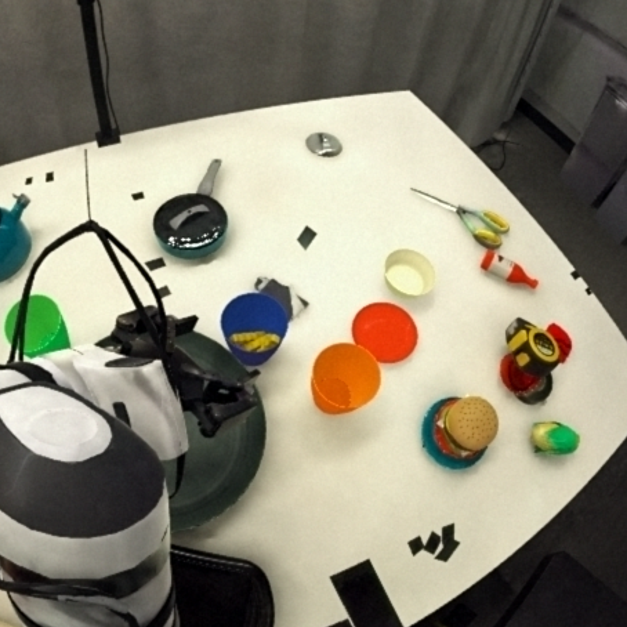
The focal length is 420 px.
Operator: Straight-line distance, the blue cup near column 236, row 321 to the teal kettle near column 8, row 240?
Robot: About 360 millimeters
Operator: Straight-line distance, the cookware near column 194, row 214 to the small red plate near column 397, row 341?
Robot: About 346 millimeters
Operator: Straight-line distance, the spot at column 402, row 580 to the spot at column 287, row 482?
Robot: About 186 millimeters
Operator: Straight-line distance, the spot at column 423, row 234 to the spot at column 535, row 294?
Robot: About 231 millimeters
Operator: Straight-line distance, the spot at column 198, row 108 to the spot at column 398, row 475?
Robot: About 1180 millimeters
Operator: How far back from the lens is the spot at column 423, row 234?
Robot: About 689 millimeters
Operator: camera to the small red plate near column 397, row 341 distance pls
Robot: About 573 millimeters
